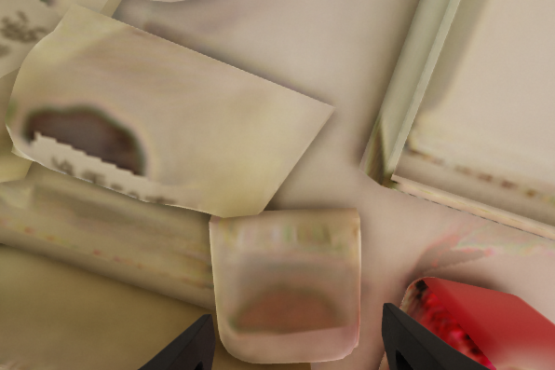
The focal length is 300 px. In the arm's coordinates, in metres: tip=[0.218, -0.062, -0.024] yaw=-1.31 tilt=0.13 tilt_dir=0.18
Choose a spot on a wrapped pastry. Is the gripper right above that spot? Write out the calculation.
Wrapped pastry: at (265, 289)
Spot straight below the gripper: (296, 285)
Error right in the image ~ -0.014 m
Error up in the image ~ -0.001 m
Image right, in the arm's axes = (cos(yaw), sin(yaw)) = (cos(-1.31), sin(-1.31)) = (0.258, -0.966)
Image up, in the arm's axes = (-sin(yaw), cos(yaw)) = (0.966, 0.258)
Move = error right * image right + error up * image up = -0.014 * (0.258, -0.966) + (-0.001) * (0.966, 0.258) = (-0.005, 0.013) m
New position = tip + move = (0.218, -0.062) + (-0.005, 0.013) = (0.213, -0.049) m
Length of the move = sqrt((-0.005)**2 + 0.013**2) = 0.014 m
Lined up (within 0.02 m)? 0.014 < 0.02, so yes
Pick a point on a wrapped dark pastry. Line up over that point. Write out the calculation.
Wrapped dark pastry: at (99, 102)
Spot straight below the gripper: (296, 285)
Error right in the image ~ -0.075 m
Error up in the image ~ 0.082 m
Image right, in the arm's axes = (cos(yaw), sin(yaw)) = (cos(-1.31), sin(-1.31)) = (0.258, -0.966)
Image up, in the arm's axes = (-sin(yaw), cos(yaw)) = (0.966, 0.258)
Move = error right * image right + error up * image up = -0.075 * (0.258, -0.966) + 0.082 * (0.966, 0.258) = (0.060, 0.094) m
New position = tip + move = (0.218, -0.062) + (0.060, 0.094) = (0.278, 0.032) m
Length of the move = sqrt(0.060**2 + 0.094**2) = 0.112 m
Lined up already (within 0.02 m)? 0.112 >= 0.02, so no
